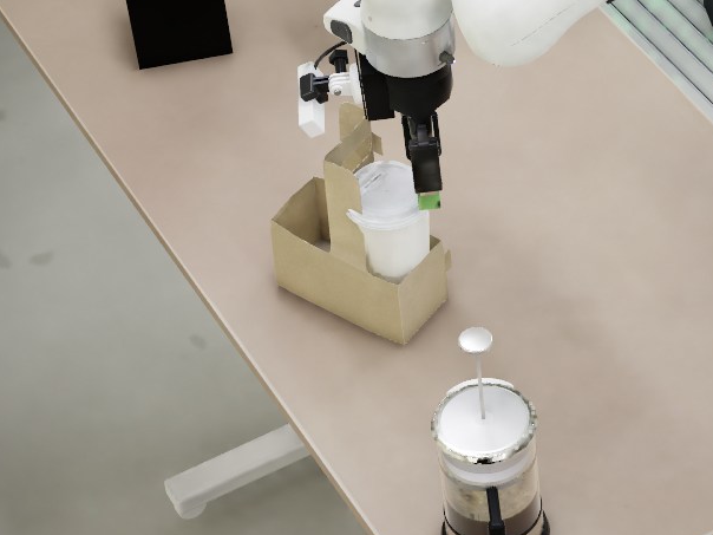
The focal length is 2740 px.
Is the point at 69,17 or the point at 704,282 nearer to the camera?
the point at 704,282

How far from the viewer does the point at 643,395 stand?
2762mm

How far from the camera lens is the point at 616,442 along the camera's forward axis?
2.721 meters

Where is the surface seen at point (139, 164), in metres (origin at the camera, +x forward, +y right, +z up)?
(3.086, -0.243, 0.115)

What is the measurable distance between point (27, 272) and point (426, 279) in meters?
1.575

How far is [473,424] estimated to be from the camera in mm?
2533

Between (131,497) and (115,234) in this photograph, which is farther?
(115,234)

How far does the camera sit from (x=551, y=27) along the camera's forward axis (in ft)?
8.149

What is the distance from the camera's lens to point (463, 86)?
123.03 inches

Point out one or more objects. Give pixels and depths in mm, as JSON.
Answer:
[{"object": "brown cardboard box", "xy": [306, 260], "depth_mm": 2856}]

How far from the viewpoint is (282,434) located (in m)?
3.905

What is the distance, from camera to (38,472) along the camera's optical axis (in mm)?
3987

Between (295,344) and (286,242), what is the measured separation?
106 millimetres

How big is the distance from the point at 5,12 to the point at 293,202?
59.4 centimetres

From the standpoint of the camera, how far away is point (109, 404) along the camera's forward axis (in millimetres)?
4070

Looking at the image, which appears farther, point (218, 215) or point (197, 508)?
point (197, 508)

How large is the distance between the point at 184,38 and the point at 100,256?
1161 millimetres

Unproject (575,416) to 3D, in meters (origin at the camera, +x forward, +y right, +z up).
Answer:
(2.751, 0.220, -0.149)
